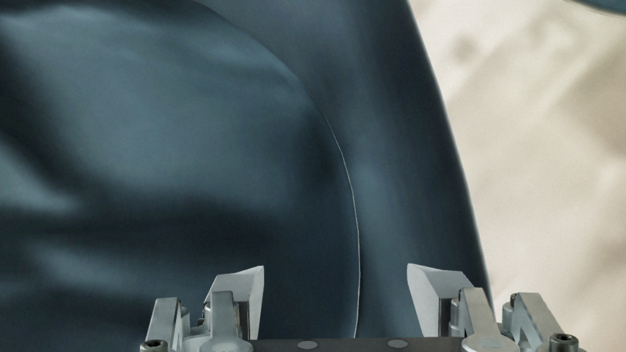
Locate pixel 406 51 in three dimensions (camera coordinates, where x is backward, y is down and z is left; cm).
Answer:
(-30.3, -6.1, -4.5)

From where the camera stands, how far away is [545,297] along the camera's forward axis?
714 millimetres

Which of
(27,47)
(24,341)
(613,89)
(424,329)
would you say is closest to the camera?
(424,329)

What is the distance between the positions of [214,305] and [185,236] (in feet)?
0.472

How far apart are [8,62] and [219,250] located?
14.4 centimetres

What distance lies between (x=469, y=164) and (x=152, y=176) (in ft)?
1.727

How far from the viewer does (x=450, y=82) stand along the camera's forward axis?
0.759 m

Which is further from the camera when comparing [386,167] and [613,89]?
[613,89]

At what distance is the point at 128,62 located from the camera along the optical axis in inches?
11.82

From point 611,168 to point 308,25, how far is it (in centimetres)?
54.2

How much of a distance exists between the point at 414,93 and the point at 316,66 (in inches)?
1.94

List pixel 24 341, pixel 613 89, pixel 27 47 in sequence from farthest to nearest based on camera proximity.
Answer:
pixel 613 89 > pixel 27 47 > pixel 24 341

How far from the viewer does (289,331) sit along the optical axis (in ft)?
0.902

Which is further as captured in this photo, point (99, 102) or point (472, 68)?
point (472, 68)

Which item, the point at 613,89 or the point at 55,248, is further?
the point at 613,89

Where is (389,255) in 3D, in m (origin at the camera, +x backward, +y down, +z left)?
(-0.290, 0.037, -0.035)

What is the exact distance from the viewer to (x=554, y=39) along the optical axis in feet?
2.444

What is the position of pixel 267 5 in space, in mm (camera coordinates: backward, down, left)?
(-311, -85, 23)

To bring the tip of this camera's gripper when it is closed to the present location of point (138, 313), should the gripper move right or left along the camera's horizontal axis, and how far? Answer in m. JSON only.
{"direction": "left", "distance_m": 0.087}

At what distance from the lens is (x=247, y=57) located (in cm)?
30.5

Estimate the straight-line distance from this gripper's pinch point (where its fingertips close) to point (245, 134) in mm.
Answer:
91

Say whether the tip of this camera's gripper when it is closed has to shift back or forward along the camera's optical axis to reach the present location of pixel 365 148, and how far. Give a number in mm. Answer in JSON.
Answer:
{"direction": "forward", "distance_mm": 63}

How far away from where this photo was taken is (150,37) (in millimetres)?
304

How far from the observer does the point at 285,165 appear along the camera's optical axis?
0.292 metres

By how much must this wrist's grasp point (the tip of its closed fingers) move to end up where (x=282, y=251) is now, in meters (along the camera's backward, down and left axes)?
(-0.047, -0.002, 0.022)

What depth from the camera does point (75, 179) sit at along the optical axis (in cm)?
29.3

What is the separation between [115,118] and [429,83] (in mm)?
153
